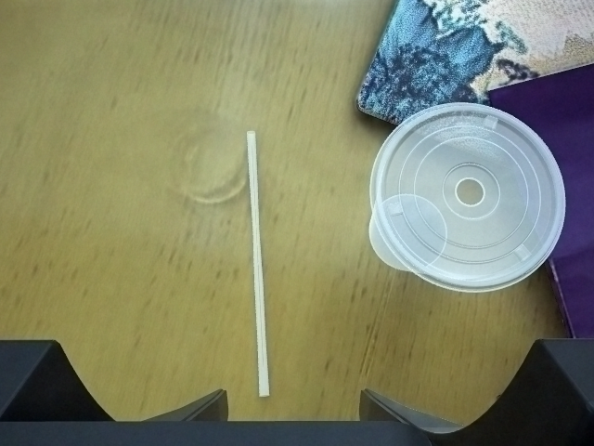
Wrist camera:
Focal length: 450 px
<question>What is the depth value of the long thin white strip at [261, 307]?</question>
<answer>~330mm</answer>
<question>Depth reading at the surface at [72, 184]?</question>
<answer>~351mm</answer>
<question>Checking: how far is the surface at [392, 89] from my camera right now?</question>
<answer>~354mm</answer>
